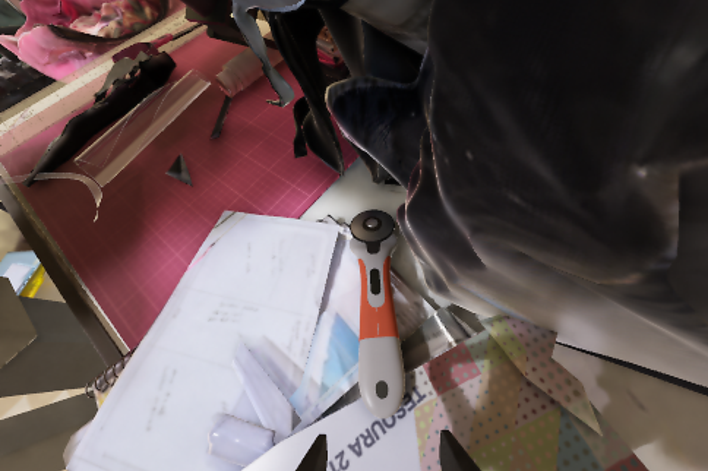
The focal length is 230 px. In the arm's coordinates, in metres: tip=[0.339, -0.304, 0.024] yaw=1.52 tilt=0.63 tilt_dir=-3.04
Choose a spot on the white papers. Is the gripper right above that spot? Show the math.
White papers: pixel (269, 291)
Going straight down, the gripper lands at: (389, 412)
Offset right in the image ≈ -0.113 m
Offset up in the image ≈ 0.086 m
Image right, in the arm's axes = (cos(yaw), sin(yaw)) = (cos(1.52), sin(1.52)) = (0.051, 0.999)
Image up, in the arm's axes = (-sin(yaw), cos(yaw)) = (-0.999, 0.051)
Move = offset right · image right + offset up · image up = -0.113 · (0.051, 0.999) + 0.086 · (-0.999, 0.051) = (-0.092, -0.109) m
Goal = tip + move = (0.339, -0.304) + (-0.092, -0.109) = (0.247, -0.413) m
Distance to move = √((-0.092)² + (-0.109)²) = 0.143 m
Lined up (within 0.02 m)? 0.143 ≥ 0.02, so no
